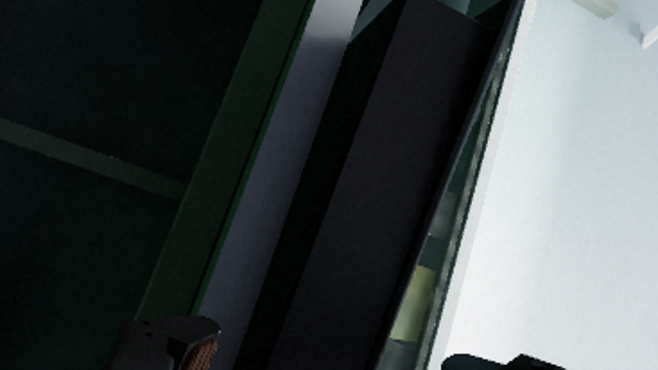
* **pixel (612,191) camera distance:** 115 centimeters
* **pixel (524,349) z-depth:** 102 centimeters
* **line length pixel (639,304) to pixel (164,149):** 130 centimeters
* **pixel (164,149) camera distance:** 82 centimeters
